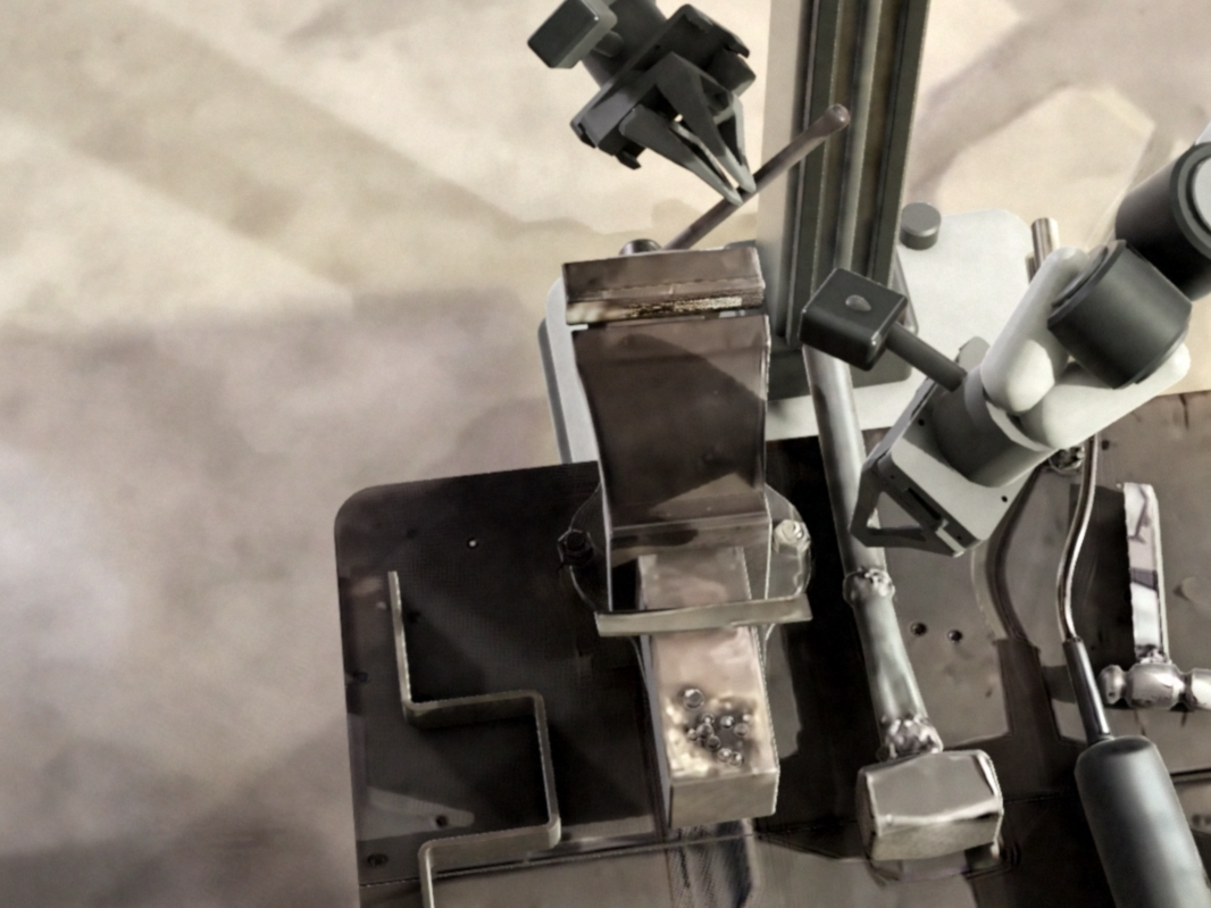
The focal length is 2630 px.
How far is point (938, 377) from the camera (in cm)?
129.9
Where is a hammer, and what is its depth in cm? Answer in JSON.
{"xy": [940, 806], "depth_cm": 143.4}
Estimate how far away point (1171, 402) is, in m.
1.624
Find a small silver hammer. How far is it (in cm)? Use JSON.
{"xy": [1147, 599], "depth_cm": 152.6}
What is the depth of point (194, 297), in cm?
267.3
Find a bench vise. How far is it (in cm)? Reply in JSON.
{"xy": [681, 407], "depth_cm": 143.7}
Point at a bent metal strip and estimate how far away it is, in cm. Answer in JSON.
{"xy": [475, 706], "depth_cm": 148.1}
